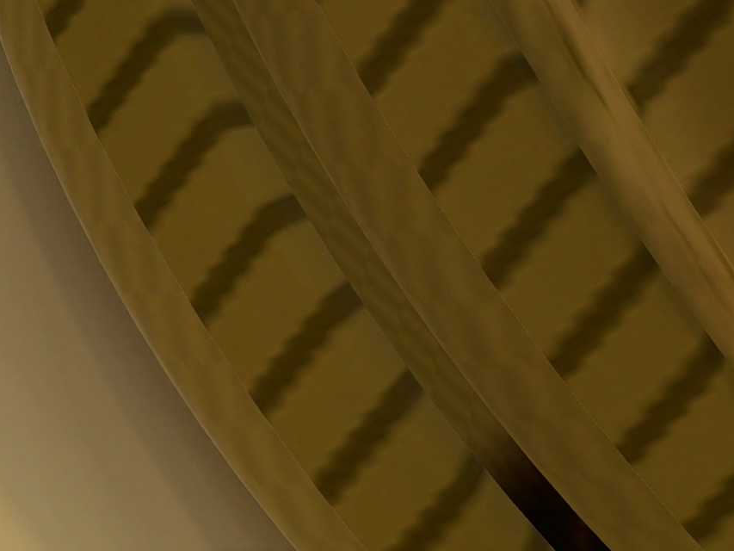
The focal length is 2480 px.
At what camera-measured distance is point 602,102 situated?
39.3 cm

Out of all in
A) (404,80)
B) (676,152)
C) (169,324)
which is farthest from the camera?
(169,324)

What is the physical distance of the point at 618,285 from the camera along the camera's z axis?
0.40 meters

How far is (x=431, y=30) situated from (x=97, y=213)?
81 mm

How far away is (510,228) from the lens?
1.331 ft

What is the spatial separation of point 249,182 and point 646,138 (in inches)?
2.82

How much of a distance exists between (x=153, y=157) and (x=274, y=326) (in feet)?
0.12

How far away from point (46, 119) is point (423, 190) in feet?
0.27

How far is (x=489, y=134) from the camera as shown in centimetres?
40.3

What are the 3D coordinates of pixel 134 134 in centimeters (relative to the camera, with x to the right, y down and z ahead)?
(-4.0, -2.4, 42.8)

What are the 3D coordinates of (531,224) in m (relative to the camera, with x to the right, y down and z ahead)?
(0.027, -0.008, 0.404)

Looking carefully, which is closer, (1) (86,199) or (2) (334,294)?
(2) (334,294)

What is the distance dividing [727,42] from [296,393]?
101 millimetres

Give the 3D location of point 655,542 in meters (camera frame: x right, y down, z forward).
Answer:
(0.050, 0.047, 0.435)

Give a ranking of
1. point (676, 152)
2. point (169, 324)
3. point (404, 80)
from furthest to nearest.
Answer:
1. point (169, 324)
2. point (404, 80)
3. point (676, 152)

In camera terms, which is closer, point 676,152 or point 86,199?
point 676,152

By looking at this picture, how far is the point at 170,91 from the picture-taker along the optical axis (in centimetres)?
42.3

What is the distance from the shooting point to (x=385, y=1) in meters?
0.41

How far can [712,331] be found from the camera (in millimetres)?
406

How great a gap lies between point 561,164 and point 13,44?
0.12 metres

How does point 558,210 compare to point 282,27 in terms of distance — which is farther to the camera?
point 282,27

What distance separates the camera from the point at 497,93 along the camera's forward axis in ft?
1.31

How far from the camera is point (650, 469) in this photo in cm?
41.4
